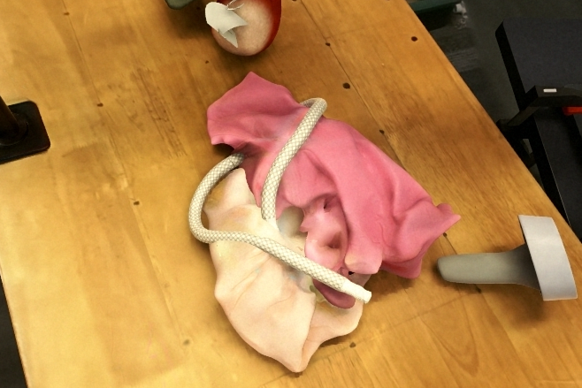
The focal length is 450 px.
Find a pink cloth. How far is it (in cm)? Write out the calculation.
Position in the image: (337, 168)
Edges: (289, 163), (421, 258)
Apparent size = sqrt((421 - 289)^2 + (258 - 163)^2) = 163 px
Real size ≈ 14.5 cm
Depth = focal length * real size / apparent size = 450 * 14.5 / 163 = 40.0 cm
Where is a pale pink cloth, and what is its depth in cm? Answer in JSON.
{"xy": [257, 305], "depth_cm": 39.6}
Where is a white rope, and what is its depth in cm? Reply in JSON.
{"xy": [209, 238], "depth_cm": 43.4}
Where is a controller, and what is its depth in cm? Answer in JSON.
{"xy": [546, 266], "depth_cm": 38.8}
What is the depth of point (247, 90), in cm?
52.0
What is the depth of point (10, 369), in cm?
123.9
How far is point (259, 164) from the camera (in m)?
0.431
